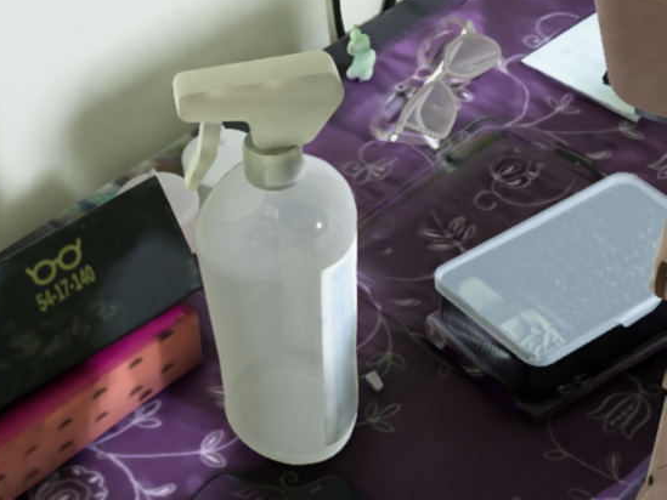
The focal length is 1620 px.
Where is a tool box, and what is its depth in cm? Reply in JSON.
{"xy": [602, 314], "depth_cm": 91.5}
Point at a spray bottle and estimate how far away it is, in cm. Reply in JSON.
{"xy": [292, 266], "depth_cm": 79.6}
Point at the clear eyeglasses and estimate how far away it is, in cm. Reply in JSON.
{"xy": [435, 109], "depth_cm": 112.5}
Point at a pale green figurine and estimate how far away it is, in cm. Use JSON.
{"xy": [361, 45], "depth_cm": 115.0}
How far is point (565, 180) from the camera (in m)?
1.081
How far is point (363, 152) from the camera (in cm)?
111.1
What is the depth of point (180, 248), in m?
0.939
